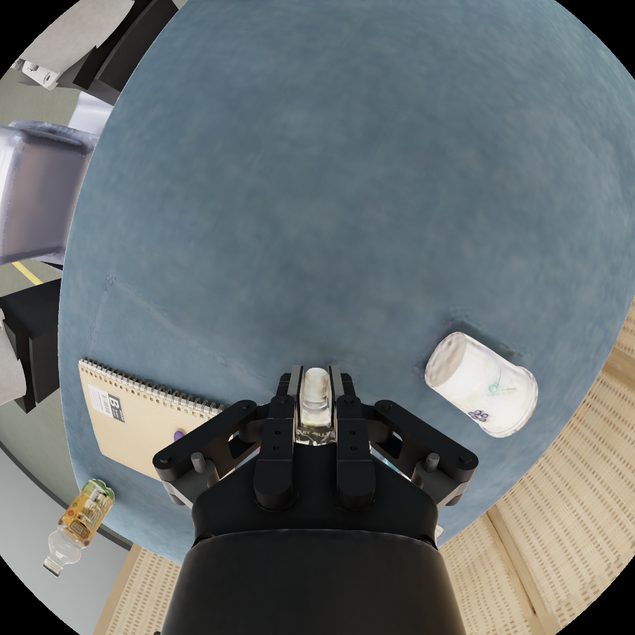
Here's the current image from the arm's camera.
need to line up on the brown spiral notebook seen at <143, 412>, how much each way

0.188 m left, 0.080 m down

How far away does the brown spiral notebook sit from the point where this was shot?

0.243 m

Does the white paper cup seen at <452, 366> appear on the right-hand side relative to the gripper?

Yes

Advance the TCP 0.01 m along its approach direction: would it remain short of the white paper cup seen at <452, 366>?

Yes

